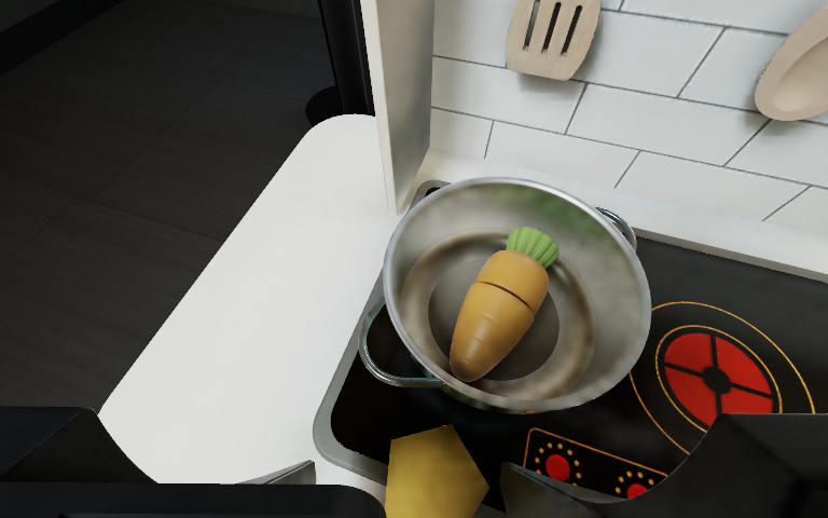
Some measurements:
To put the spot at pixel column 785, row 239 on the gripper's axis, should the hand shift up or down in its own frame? up
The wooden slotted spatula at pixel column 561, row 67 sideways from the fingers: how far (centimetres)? 8.0 right
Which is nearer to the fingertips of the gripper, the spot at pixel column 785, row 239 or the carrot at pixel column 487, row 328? carrot at pixel column 487, row 328
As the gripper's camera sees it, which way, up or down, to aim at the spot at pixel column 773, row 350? up
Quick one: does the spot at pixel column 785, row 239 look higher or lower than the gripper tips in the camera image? higher
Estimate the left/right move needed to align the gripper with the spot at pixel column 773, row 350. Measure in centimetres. 20.3 right
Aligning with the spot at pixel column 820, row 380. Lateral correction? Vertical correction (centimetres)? 21.9 right; 0.5 up
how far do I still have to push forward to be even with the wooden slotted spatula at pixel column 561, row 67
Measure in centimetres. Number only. 10.3
